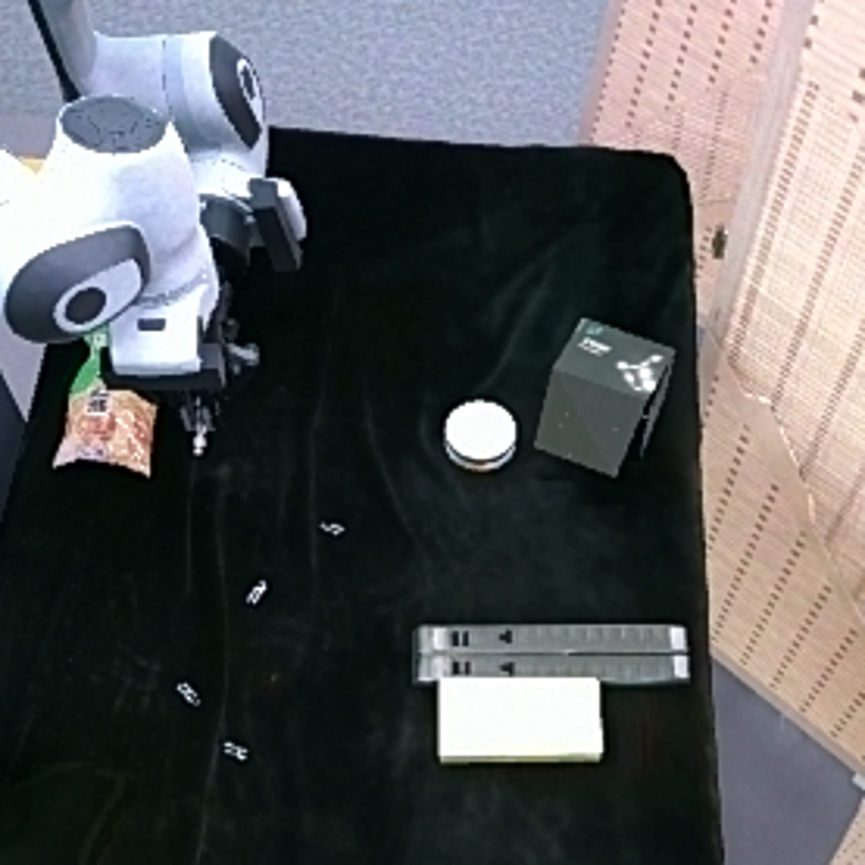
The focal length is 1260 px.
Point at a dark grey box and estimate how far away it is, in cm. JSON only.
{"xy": [576, 416], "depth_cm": 128.7}
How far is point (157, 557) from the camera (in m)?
1.25
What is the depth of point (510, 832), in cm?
115.5
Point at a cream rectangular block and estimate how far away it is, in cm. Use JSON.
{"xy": [516, 726], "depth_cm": 118.5}
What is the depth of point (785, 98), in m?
1.20
